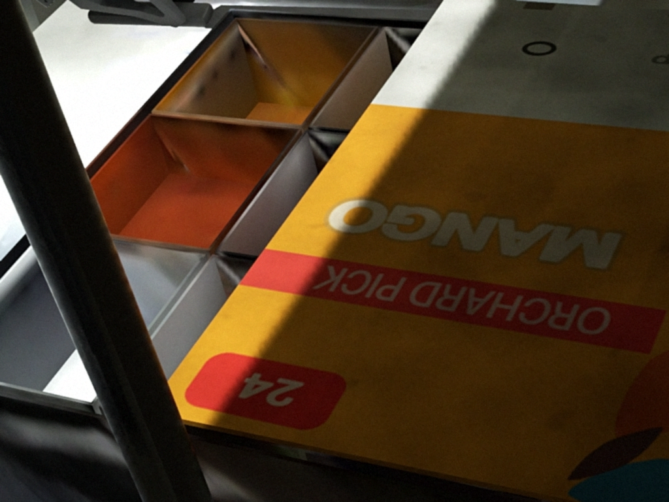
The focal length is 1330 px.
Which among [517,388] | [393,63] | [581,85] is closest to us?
[517,388]

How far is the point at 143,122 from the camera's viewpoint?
2.384ft

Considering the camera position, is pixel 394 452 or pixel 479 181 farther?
pixel 479 181

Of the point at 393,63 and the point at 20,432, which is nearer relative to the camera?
the point at 20,432

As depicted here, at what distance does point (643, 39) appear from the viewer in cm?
68.6

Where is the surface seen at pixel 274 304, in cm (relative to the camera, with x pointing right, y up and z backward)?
(-2.6, -2.4, -58.0)

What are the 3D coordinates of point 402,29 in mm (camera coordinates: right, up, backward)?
(38, 126, -752)

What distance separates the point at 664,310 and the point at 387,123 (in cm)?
19.9

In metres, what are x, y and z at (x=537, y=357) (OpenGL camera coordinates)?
(0.080, -0.042, -0.524)

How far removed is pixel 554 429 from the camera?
49.3 cm

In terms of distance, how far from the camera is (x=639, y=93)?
2.134 feet

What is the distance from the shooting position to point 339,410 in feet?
1.714

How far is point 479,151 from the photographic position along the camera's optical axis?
639 mm

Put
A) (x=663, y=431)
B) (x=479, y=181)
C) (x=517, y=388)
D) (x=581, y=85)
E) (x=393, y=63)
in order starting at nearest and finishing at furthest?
(x=663, y=431) → (x=517, y=388) → (x=479, y=181) → (x=581, y=85) → (x=393, y=63)

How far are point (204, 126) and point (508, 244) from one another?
21.1 cm

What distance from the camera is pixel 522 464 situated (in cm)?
48.3

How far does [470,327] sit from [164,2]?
1.737ft

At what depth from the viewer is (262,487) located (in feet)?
1.736

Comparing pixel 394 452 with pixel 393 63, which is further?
pixel 393 63

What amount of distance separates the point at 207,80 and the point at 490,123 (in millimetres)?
199

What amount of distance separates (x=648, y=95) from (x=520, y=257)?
131mm

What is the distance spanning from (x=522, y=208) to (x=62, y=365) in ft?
0.839

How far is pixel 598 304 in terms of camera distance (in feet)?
1.772
